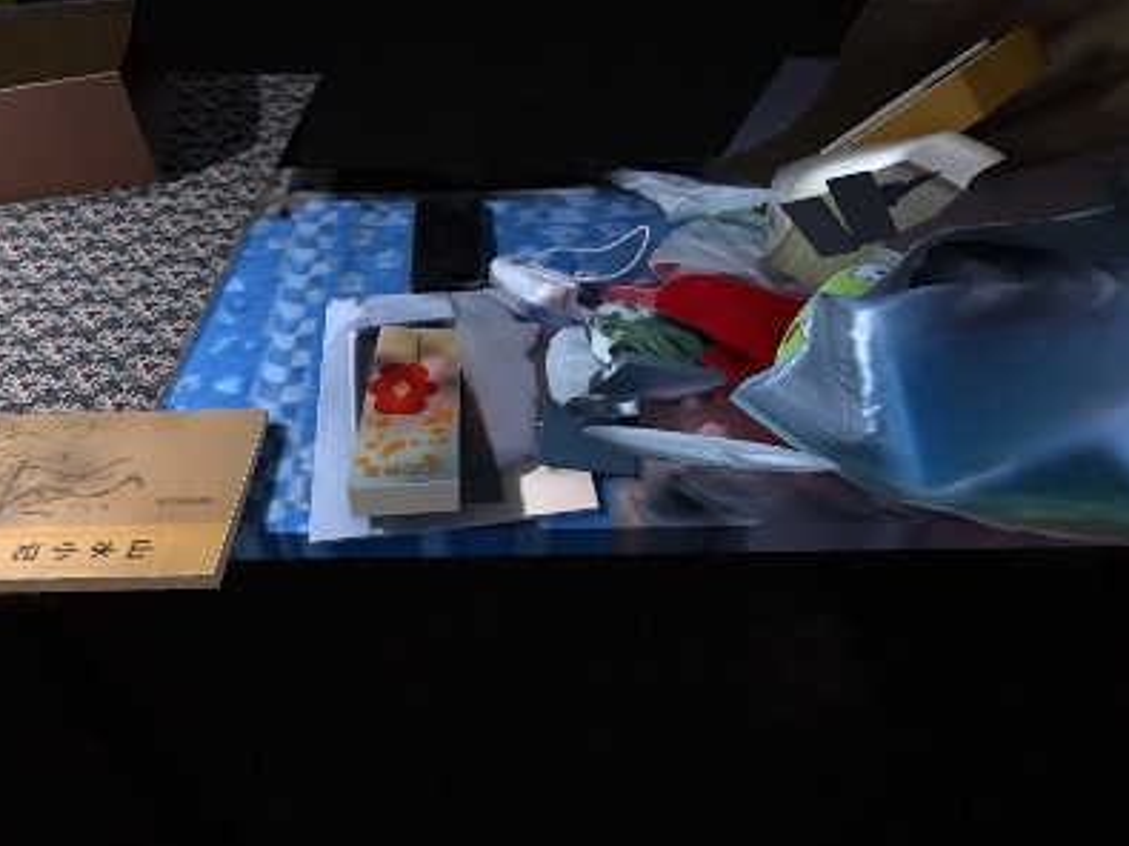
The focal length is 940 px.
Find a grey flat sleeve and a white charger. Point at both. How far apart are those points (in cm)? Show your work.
Grey flat sleeve: at (510, 352), depth ≈ 76.2 cm
White charger: at (510, 281), depth ≈ 82.4 cm
Gap across the image ≈ 7.4 cm
Depth gap = 82.4 - 76.2 = 6.2 cm
Total distance = √(gap across the image² + depth gap²) = √(7.4² + 6.2²) = 9.7 cm
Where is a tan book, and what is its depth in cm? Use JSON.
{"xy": [167, 501], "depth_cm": 67.1}
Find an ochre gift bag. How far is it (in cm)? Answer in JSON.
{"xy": [953, 112], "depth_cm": 74.1}
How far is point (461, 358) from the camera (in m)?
0.753
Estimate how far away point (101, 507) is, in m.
0.669
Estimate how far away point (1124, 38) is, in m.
0.840
